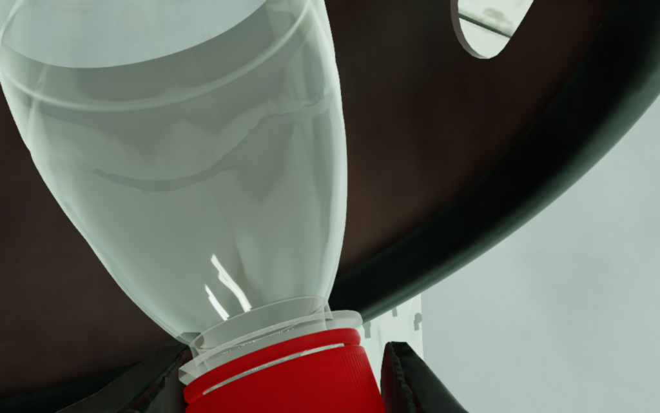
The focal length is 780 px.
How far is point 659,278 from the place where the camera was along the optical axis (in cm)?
58.5

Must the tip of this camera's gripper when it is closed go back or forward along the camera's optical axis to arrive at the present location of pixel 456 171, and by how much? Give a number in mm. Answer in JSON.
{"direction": "forward", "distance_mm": 25}

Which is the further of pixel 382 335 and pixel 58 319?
pixel 382 335

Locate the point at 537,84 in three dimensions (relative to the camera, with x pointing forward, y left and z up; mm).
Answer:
(143, -38, 22)

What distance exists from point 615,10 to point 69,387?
145mm

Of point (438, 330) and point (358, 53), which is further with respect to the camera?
point (438, 330)

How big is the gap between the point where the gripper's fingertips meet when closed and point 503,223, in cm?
4.7

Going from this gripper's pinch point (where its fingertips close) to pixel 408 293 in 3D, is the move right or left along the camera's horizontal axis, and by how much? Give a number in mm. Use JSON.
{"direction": "right", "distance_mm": 24}

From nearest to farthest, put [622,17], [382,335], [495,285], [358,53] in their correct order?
[622,17], [358,53], [382,335], [495,285]

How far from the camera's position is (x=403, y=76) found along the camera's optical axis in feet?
0.58

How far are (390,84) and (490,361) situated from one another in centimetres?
54.1

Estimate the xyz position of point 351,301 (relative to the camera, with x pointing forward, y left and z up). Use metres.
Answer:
(0.181, -0.005, -0.022)

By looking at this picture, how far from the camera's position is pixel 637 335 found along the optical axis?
0.59 meters

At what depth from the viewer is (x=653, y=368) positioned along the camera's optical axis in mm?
584

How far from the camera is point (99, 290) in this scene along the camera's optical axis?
0.20m

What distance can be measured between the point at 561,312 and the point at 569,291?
0.062ft

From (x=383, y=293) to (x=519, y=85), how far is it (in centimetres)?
5.7

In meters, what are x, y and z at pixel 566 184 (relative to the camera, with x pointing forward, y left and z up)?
(0.142, -0.043, 0.004)

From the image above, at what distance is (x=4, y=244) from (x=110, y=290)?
0.03m

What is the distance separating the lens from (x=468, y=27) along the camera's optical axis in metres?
0.55

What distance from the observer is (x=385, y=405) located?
0.14 meters

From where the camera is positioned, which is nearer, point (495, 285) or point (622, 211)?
point (622, 211)

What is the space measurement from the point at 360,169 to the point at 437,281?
33 millimetres

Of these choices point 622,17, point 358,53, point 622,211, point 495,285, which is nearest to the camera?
point 622,17

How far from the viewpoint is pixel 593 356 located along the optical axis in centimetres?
61.6

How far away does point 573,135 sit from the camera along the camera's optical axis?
13.3 centimetres

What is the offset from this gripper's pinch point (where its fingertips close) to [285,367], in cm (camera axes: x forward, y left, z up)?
(-2.1, 0.0, -0.2)
